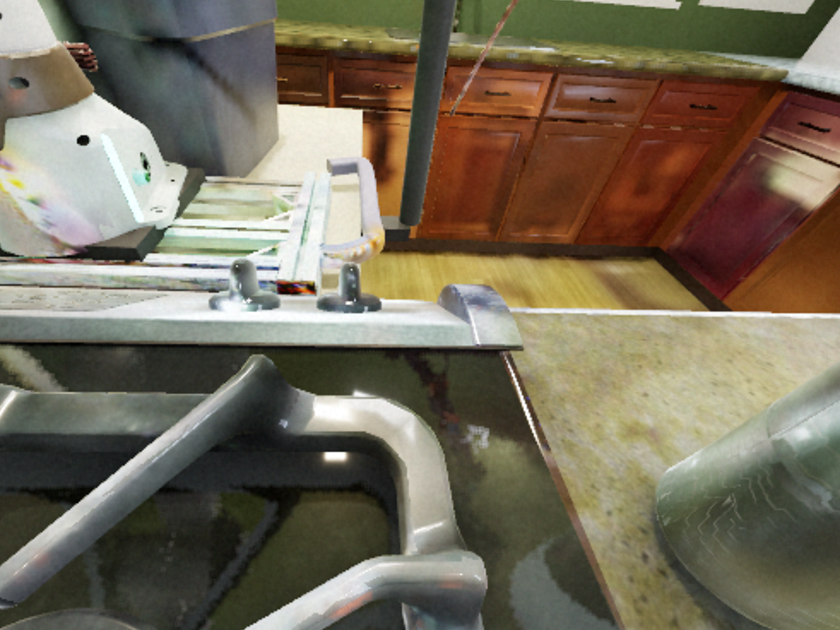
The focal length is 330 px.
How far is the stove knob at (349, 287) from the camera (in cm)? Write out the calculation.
Real size ≈ 3.3 cm
Opposite edges: (349, 262), (349, 313)
Size in the image = 313 − 262 = 51 px
Distance from the camera = focal length × real size / size in the image = 330 × 3.3 / 51 = 21.4 cm
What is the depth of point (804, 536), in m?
0.083
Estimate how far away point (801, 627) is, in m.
0.095
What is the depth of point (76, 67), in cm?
28.4
